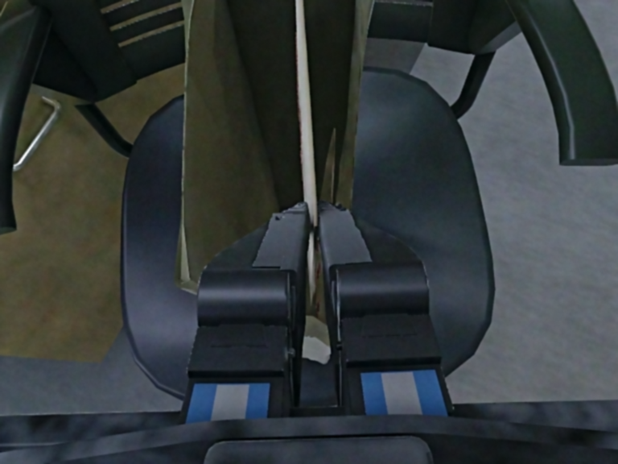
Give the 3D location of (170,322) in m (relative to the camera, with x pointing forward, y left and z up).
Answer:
(0.621, 0.177, -0.116)

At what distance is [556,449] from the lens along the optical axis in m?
0.064

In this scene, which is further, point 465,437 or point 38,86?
point 38,86

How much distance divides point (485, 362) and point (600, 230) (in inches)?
17.68

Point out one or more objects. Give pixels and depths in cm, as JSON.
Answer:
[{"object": "flat tan sheet", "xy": [307, 116], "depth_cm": 15.0}]

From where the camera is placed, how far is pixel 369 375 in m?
0.084

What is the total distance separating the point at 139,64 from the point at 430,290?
0.467 metres

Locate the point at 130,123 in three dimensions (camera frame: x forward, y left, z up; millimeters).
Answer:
(822, 303, 184)

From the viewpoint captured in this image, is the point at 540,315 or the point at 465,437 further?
the point at 540,315

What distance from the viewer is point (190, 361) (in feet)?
0.279

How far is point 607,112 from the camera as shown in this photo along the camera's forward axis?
15.59 inches

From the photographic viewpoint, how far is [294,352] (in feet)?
0.305

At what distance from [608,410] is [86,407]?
4.211 feet

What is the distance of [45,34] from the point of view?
1.565 feet

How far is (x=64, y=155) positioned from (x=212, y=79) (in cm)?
54.1

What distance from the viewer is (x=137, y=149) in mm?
684

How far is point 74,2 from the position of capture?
1.628 feet

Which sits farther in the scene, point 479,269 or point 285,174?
point 479,269
